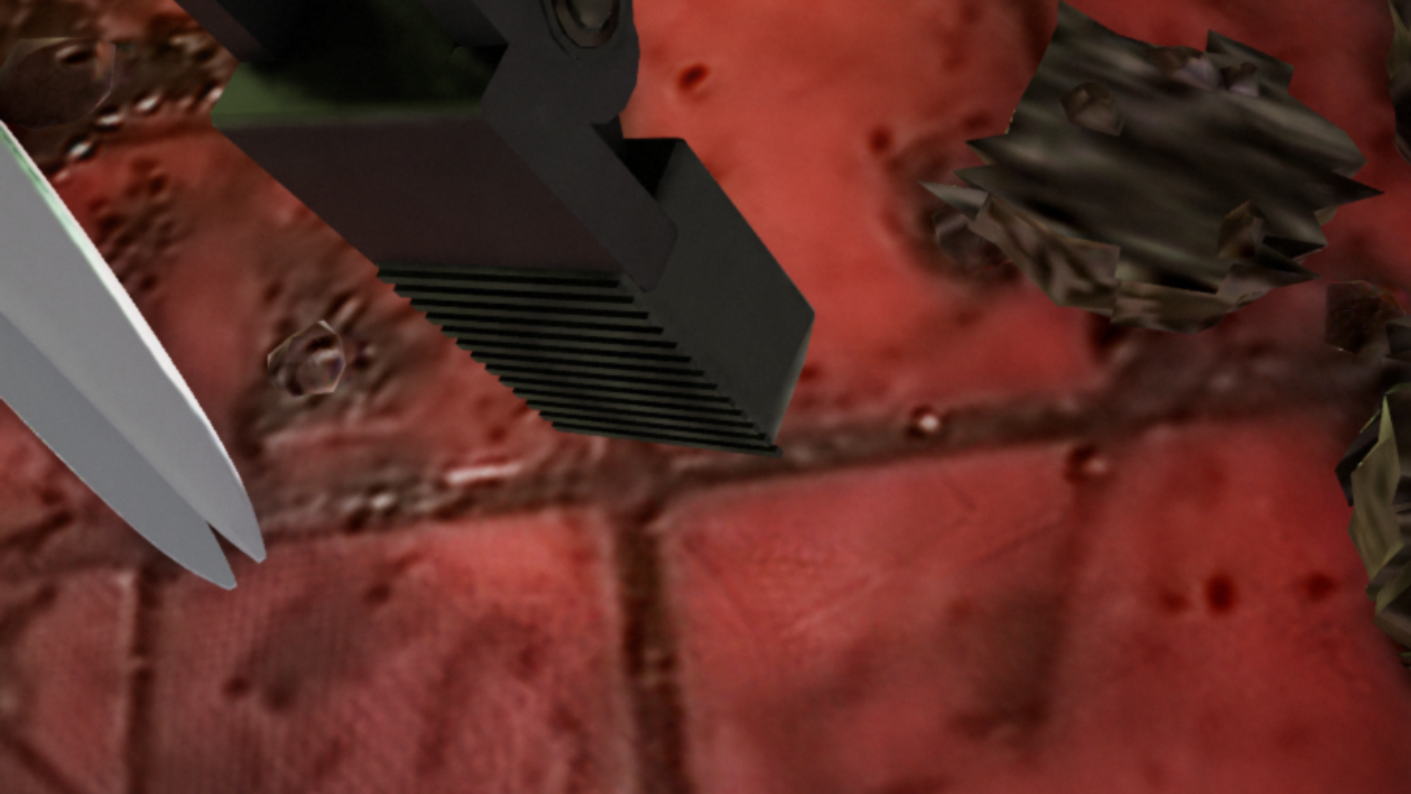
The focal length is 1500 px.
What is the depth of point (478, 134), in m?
0.064
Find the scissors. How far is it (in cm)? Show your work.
Location: (53, 355)
Opposite edges: (21, 420), (152, 330)
Size in the image = √((152 - 21)² + (420 - 330)²) = 159 px
Real size ≈ 1.5 cm
Distance from the camera = focal length · real size / size in the image = 1500 · 1.5 / 159 = 14.2 cm
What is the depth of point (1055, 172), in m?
0.136
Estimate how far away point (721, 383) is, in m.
0.079
